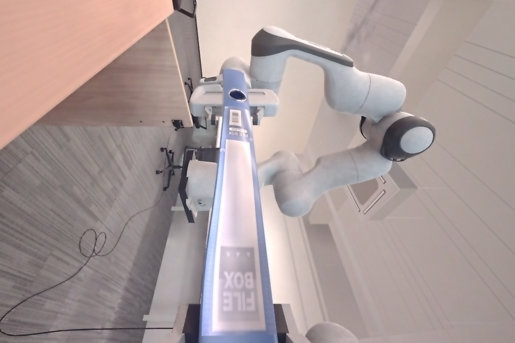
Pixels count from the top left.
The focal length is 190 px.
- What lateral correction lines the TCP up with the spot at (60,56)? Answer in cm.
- left by 15.8 cm
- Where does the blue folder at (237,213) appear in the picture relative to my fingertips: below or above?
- above
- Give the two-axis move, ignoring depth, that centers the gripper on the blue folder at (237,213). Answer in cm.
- right by 0.2 cm, up by 4.6 cm
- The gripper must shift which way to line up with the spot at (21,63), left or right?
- left
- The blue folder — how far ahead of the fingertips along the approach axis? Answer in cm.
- around 2.8 cm
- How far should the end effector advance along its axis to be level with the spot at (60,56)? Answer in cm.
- around 9.8 cm
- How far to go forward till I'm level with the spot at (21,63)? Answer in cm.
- around 6.3 cm
